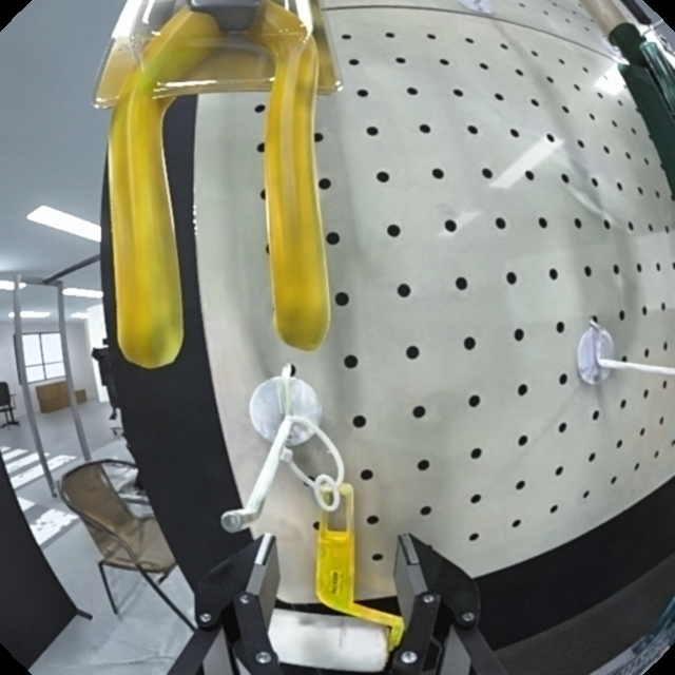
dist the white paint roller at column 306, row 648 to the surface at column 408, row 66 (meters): 0.359
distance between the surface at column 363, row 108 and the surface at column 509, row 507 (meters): 0.240
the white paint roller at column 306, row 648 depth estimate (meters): 0.124
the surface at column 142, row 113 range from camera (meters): 0.052
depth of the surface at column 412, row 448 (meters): 0.145
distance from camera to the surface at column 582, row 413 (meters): 0.142
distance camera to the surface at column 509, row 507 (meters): 0.145
